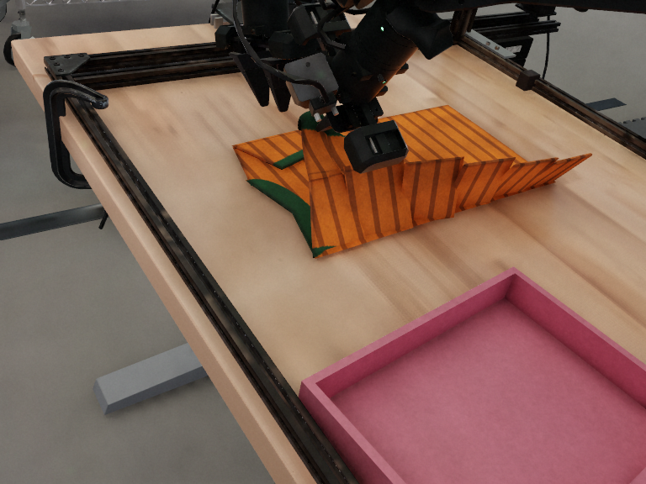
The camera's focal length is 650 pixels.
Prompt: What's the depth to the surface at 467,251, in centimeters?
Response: Approx. 74.9 centimeters

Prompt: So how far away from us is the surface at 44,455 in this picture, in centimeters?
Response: Approx. 132.1 centimeters

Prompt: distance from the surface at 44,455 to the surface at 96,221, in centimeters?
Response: Approx. 76.7 centimeters

